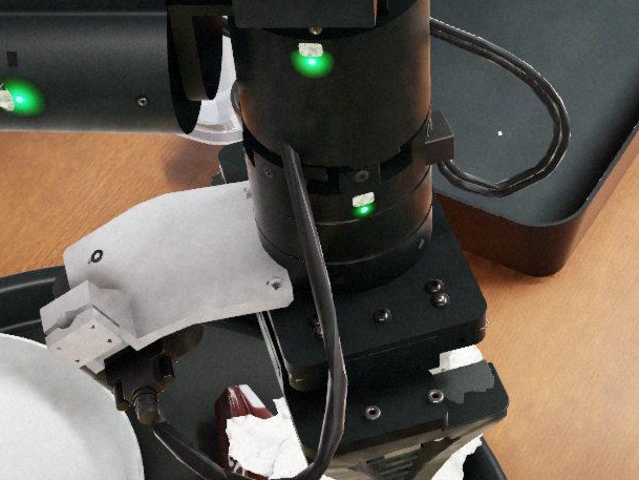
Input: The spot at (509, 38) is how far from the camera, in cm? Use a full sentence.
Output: The depth of the spot at (509, 38) is 78 centimeters.
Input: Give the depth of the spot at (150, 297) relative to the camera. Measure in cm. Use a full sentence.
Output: The photo places the spot at (150, 297) at a depth of 46 centimeters.
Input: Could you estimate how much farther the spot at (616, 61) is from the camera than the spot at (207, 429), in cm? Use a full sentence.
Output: How much farther the spot at (616, 61) is than the spot at (207, 429) from the camera: 13 centimeters.
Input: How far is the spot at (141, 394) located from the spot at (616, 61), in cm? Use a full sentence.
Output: distance from the spot at (141, 394) to the spot at (616, 61) is roughly 39 centimeters
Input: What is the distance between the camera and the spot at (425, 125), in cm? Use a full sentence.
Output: The z-distance from the camera to the spot at (425, 125) is 43 centimeters.
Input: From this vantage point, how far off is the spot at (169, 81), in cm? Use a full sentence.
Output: The camera sees the spot at (169, 81) at a depth of 40 centimeters.
